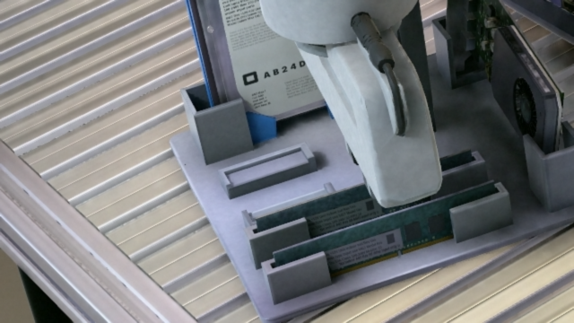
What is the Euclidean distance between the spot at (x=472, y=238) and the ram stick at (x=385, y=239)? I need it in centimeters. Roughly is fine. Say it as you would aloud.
five centimetres
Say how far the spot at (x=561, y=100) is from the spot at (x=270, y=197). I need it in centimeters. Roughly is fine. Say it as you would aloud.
nineteen centimetres
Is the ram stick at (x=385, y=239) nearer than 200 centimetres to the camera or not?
yes
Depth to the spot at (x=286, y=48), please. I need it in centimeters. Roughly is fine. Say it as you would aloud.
one hundred twenty-one centimetres
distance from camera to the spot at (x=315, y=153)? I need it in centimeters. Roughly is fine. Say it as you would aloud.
one hundred twenty-two centimetres
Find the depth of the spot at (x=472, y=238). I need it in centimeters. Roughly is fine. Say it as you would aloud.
one hundred twelve centimetres
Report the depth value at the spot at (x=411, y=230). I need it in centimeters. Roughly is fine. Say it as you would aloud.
one hundred eleven centimetres
